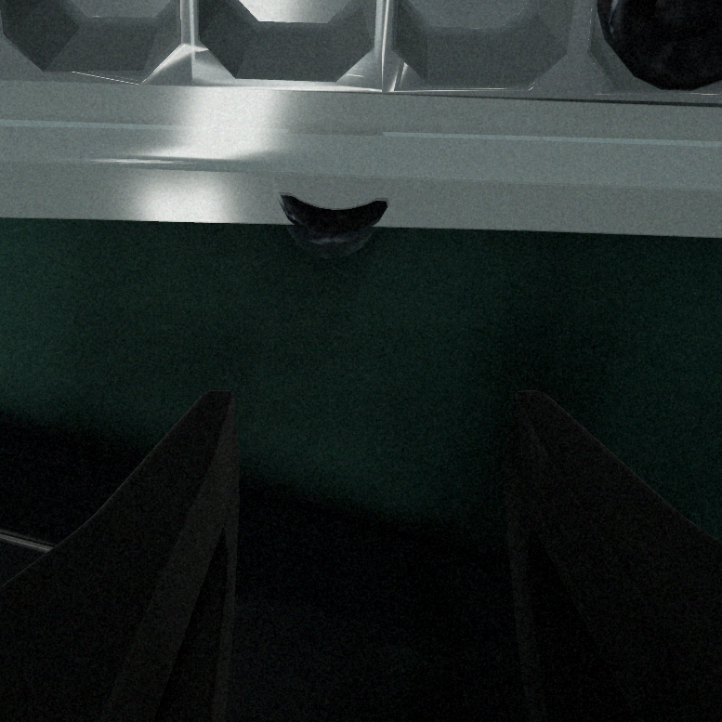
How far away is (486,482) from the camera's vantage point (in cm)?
16.8

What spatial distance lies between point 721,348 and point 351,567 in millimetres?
61

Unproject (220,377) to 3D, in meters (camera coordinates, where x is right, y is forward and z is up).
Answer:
(-0.020, 0.158, -0.002)

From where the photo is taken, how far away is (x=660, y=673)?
0.071 meters

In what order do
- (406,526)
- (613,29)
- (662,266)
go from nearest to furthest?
(613,29) → (662,266) → (406,526)

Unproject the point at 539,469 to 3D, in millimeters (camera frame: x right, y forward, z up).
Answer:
(16, 103, -10)

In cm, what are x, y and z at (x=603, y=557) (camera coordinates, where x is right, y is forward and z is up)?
(1.8, 8.3, -1.4)

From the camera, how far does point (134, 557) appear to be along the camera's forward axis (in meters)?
0.078

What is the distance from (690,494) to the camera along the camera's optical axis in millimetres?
169

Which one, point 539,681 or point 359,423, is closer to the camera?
point 539,681

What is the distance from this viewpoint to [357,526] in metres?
0.169

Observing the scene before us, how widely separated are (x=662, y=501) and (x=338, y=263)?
71 mm

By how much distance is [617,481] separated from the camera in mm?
92

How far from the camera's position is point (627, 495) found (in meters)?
0.089

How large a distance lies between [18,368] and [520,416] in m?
0.079

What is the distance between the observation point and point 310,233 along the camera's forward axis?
12.6cm

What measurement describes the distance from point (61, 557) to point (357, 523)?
3.73 inches

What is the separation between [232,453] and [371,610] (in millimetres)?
50

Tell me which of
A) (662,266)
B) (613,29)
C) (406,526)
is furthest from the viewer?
(406,526)

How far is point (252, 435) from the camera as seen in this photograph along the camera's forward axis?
0.163 m

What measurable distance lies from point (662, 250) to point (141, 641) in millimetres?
101

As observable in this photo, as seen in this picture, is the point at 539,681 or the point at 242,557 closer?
the point at 539,681

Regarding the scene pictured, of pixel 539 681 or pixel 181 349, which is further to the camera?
pixel 181 349
